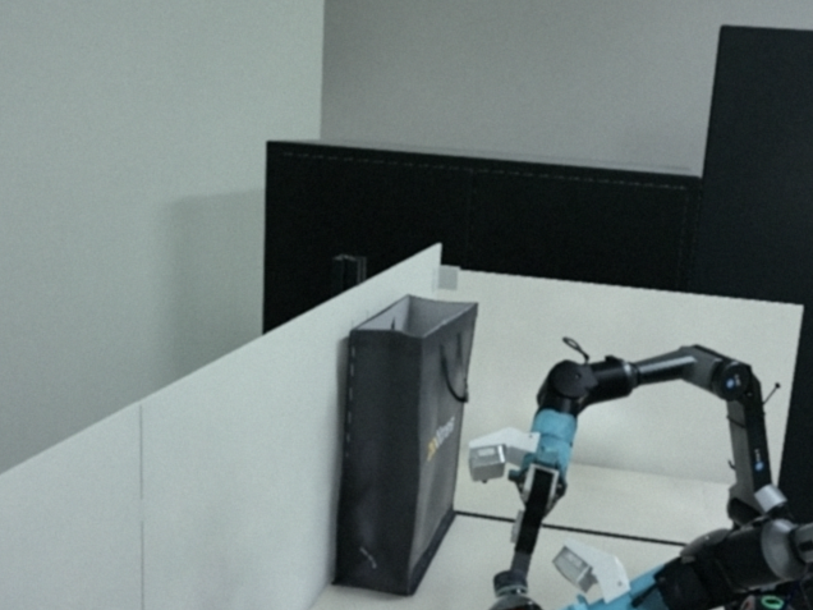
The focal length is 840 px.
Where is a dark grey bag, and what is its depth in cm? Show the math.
Pixel: (375, 539)
Edge pixels: (385, 593), (416, 295)
Span in the image = √((416 − 385)² + (593 − 295)²) = 300 px
Physical span ≈ 48.9 cm
Depth = focal length × physical span ÷ span in the image = 840 × 48.9 ÷ 300 = 136.9 cm
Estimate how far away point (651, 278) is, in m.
2.028
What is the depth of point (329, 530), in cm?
125.7
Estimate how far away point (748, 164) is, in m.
2.231
